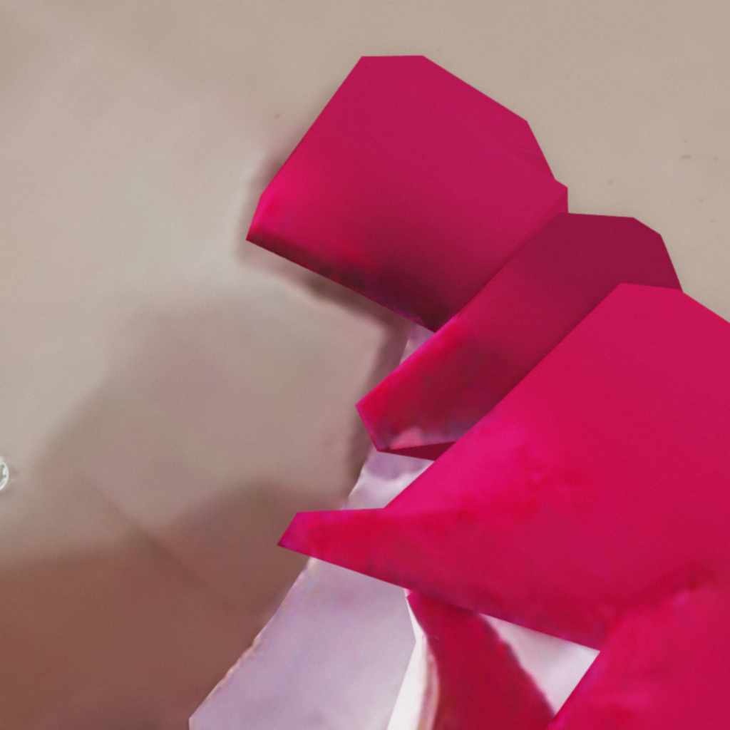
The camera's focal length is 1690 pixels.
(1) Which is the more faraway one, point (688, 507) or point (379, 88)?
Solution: point (379, 88)
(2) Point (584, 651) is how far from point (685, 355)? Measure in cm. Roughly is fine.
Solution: 17 cm
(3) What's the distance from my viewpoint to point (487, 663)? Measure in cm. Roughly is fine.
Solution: 86 cm
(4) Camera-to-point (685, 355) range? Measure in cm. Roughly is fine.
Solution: 89 cm
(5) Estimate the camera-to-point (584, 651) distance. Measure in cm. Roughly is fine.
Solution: 85 cm
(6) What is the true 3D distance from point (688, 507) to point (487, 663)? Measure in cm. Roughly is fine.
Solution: 13 cm
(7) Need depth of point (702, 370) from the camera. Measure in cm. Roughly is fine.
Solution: 89 cm
